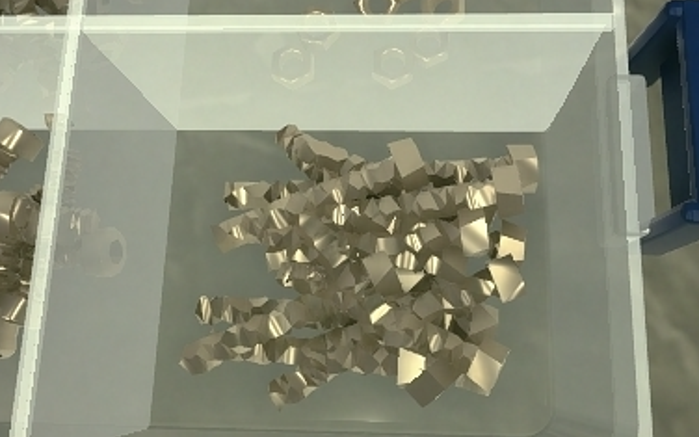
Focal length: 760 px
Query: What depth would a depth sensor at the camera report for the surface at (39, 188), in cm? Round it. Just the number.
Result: 13
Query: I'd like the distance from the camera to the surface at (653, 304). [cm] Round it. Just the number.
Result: 12
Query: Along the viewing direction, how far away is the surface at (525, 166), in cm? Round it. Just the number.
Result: 12
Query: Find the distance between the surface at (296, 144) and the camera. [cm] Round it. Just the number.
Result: 12
